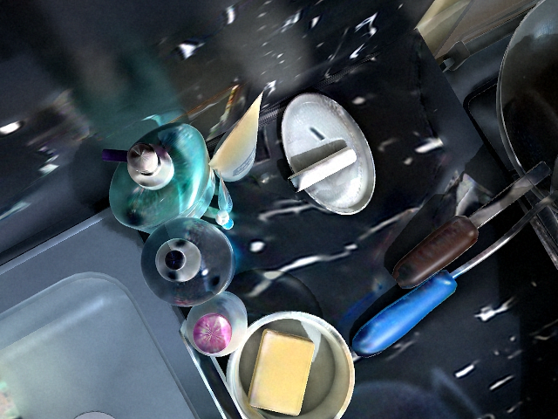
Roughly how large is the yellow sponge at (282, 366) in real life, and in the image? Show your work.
Actual span: about 7.6 cm
Edges: (272, 410), (290, 333)
Span in pixels = sqrt((290 - 272)^2 + (410 - 333)^2) = 79 px
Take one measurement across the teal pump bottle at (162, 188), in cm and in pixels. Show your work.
Actual span: about 7.1 cm
Edges: (145, 134), (172, 219)
Span in pixels = sqrt((172 - 145)^2 + (219 - 134)^2) = 89 px
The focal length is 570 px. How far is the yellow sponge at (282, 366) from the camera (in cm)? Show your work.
Distance from the camera = focal length * actual span / span in pixels = 570 * 7.6 / 79 = 54.8 cm
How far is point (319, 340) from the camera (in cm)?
59.7
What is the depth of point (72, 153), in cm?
43.0
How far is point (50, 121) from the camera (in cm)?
35.7
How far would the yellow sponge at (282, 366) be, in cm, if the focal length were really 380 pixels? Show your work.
Distance from the camera = focal length * actual span / span in pixels = 380 * 7.6 / 79 = 36.6 cm
